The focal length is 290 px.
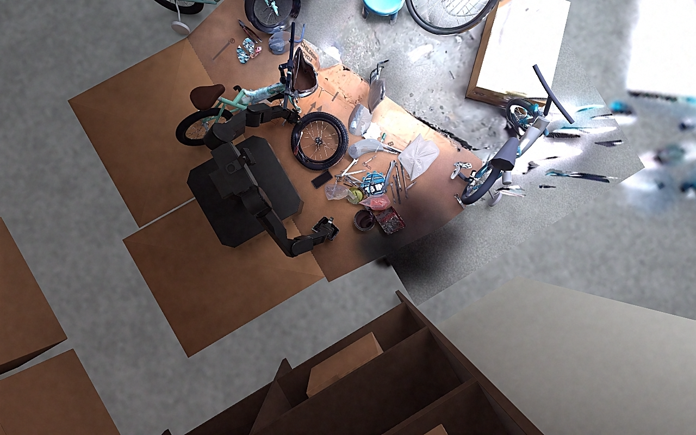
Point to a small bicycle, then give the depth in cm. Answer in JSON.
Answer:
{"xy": [499, 163], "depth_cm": 176.2}

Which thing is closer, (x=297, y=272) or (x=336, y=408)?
(x=336, y=408)

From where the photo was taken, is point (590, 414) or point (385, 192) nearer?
point (590, 414)

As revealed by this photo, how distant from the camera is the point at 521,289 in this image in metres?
2.042

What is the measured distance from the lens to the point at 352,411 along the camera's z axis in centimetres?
137.0

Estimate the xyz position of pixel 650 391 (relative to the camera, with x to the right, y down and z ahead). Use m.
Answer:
(1.016, 0.584, 0.981)

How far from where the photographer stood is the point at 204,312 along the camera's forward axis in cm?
217.5

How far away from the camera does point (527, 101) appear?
2.024 meters

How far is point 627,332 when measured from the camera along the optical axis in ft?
4.080

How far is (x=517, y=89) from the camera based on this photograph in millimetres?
2116

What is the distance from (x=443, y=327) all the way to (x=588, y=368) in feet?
3.322

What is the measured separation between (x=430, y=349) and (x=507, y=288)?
110.4cm

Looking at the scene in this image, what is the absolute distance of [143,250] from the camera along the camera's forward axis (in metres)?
2.184

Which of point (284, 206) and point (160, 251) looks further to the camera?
point (160, 251)

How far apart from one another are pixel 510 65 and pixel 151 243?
296.0 cm

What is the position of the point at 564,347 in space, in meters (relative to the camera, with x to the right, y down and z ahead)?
(1.006, 0.602, 1.354)

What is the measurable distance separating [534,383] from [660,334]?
0.510 metres

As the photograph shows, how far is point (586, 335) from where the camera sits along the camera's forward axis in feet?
4.422

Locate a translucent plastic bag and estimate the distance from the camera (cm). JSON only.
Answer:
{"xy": [357, 148], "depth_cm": 215.5}
